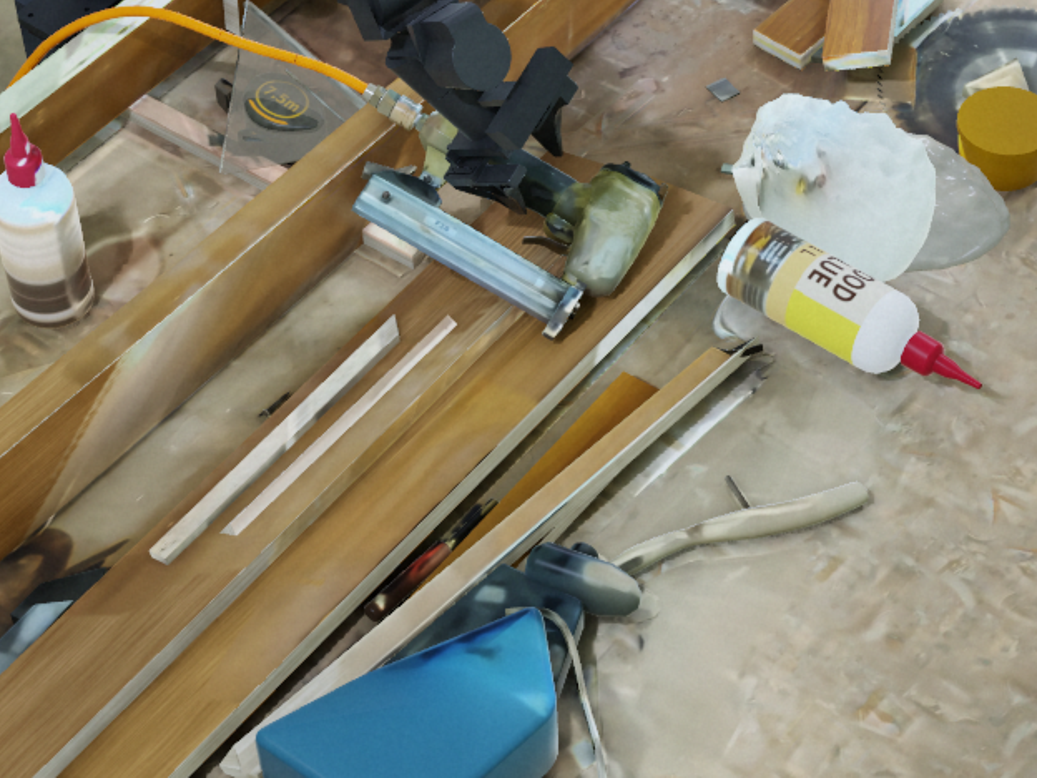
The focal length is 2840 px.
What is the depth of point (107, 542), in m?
2.439
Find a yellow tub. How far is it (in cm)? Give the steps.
Position in the image: (987, 118)
Edges: (1007, 86), (1007, 191)
Size in pixels = 191 - 86 = 105 px
Physical size ≈ 10.1 cm
Distance = focal length × physical size / size in pixels = 2840 × 10.1 / 105 = 273.2 cm
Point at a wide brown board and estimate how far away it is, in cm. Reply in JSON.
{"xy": [384, 531], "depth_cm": 239.5}
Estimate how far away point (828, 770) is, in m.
2.259
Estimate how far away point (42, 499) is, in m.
2.433
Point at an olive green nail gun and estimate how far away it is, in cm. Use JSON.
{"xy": [582, 216], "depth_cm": 255.7}
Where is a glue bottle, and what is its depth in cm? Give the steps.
Position in the image: (37, 270)
Edges: (1, 255), (83, 238)
Size in pixels = √((83 - 1)² + (255 - 238)²) = 84 px
Physical size ≈ 7.4 cm
Distance = focal length × physical size / size in pixels = 2840 × 7.4 / 84 = 250.2 cm
